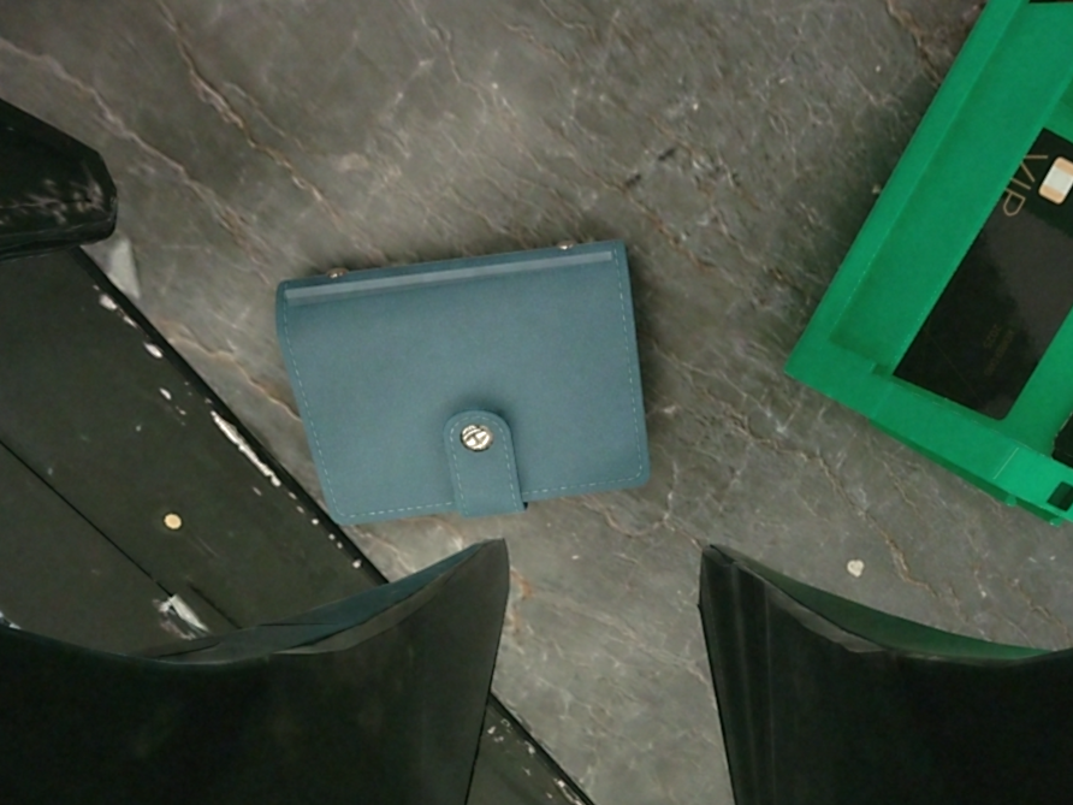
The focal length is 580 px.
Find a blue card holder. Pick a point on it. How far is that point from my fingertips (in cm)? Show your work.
Where the fingertips would meet: at (599, 533), depth ≈ 11.9 cm
Blue card holder: at (456, 414), depth ≈ 17.5 cm
Forward = object depth - fingertip depth = 17.5 - 11.9 = 5.6 cm
Right of the fingertips ≈ -4.4 cm
Down from the fingertips ≈ -2.9 cm
Total distance = √(forward² + right² + down²) = √(5.6² + (-4.4)² + (-2.9)²) = 7.7 cm
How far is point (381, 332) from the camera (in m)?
0.173
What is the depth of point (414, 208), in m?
0.184
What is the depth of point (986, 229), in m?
0.190
